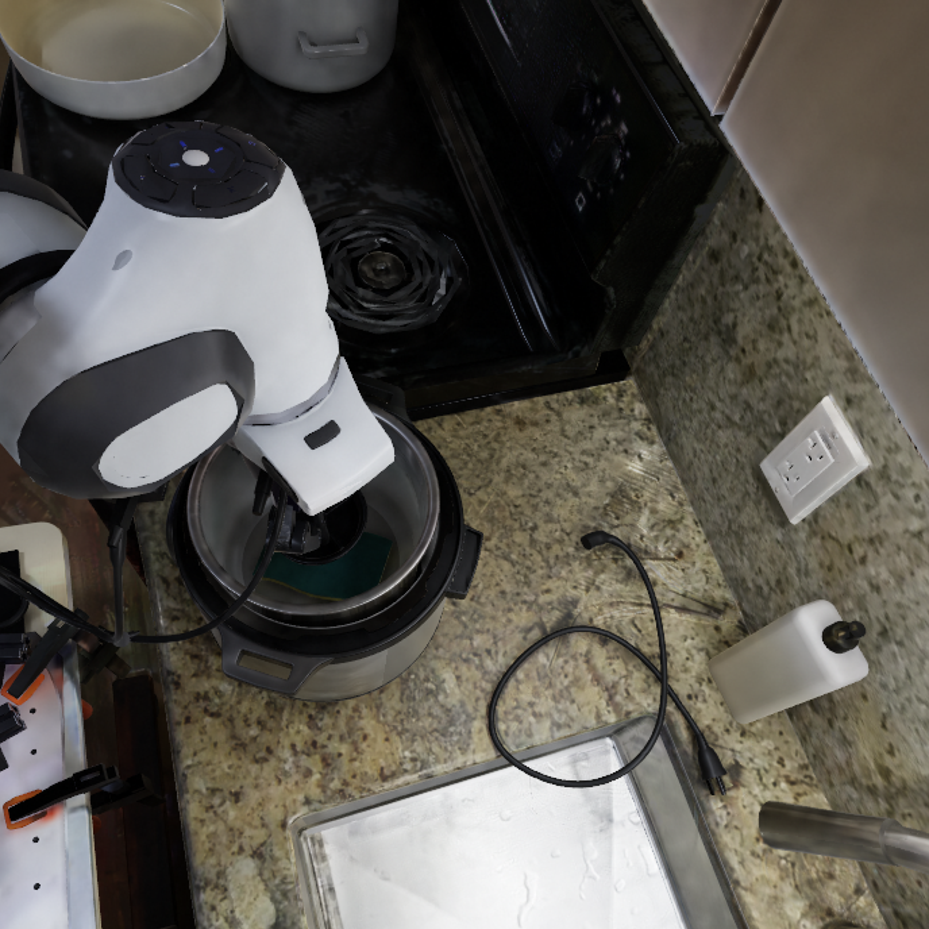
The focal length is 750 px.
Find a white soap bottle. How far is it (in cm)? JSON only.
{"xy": [750, 681], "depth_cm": 73.0}
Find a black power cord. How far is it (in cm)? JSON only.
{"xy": [710, 767], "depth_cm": 73.5}
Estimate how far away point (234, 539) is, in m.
0.713
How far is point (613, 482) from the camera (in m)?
0.885
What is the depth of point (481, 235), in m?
0.953
